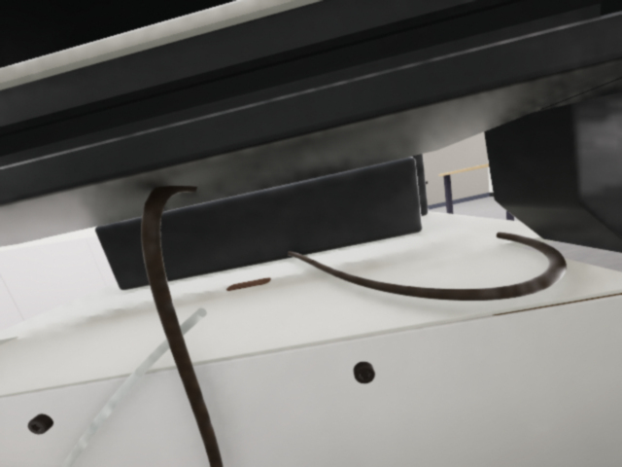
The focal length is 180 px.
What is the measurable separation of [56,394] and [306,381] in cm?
10.9

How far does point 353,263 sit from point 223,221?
0.423ft

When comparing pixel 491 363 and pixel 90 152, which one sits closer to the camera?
pixel 90 152

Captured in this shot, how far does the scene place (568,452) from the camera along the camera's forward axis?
0.08 meters

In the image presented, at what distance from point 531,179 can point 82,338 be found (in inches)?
10.35

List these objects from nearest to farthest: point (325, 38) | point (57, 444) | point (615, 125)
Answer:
point (325, 38) → point (615, 125) → point (57, 444)

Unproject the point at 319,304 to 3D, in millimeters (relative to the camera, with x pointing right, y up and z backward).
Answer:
(4, -38, -99)

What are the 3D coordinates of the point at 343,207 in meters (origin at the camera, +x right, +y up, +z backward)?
(0.031, 0.024, -0.175)

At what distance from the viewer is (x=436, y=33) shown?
0.115ft

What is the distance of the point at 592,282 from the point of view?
2.87 inches

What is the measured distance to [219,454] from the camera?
75 millimetres

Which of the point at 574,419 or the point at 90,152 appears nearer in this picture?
the point at 90,152

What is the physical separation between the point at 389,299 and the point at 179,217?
0.20 m

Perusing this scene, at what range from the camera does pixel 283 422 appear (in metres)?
0.08

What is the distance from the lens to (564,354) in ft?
0.23

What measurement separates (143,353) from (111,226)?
0.17 meters

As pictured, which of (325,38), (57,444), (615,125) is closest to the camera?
(325,38)

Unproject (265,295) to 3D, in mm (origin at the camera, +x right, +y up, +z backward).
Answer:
(-30, -41, -122)

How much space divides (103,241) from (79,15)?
0.688ft

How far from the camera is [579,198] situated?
0.227 feet

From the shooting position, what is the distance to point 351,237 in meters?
0.18

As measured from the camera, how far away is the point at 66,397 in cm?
8.0

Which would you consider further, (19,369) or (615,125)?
(19,369)
